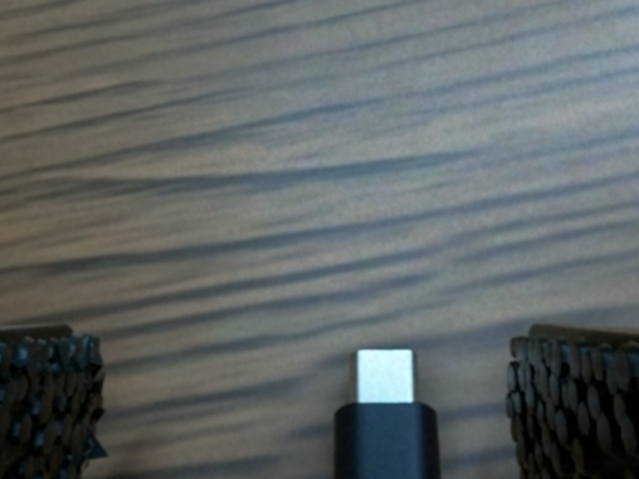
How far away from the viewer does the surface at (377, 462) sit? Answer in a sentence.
The camera sees the surface at (377, 462) at a depth of 9.3cm.

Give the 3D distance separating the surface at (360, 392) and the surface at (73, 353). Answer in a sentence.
Between the surface at (360, 392) and the surface at (73, 353), the distance is 3.7cm.

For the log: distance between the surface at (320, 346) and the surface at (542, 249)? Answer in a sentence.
The Euclidean distance from the surface at (320, 346) to the surface at (542, 249) measures 3.4cm.

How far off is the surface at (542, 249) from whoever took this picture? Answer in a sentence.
From where the picture was taken, the surface at (542, 249) is about 11.7cm away.

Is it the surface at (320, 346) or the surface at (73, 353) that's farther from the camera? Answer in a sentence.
Of the two, the surface at (320, 346) and the surface at (73, 353), the farther is the surface at (320, 346).

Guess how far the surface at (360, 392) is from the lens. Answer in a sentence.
The depth of the surface at (360, 392) is 10.1cm.

